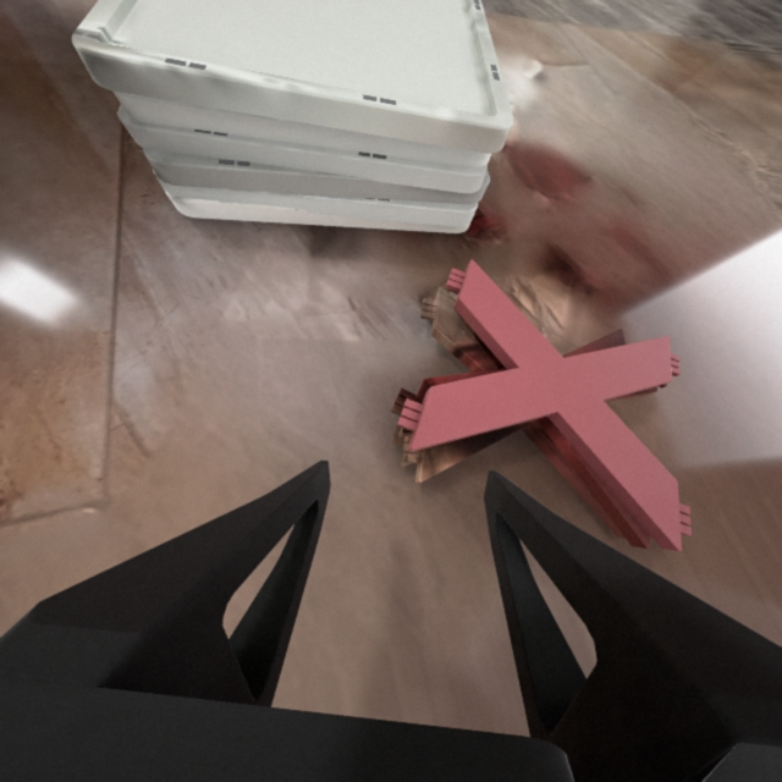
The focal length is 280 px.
- axial distance tip to the surface at (204, 73) (mm): 139
- axial distance tip to the surface at (368, 214) (mm): 214
- axial distance tip to the surface at (207, 26) (mm): 186
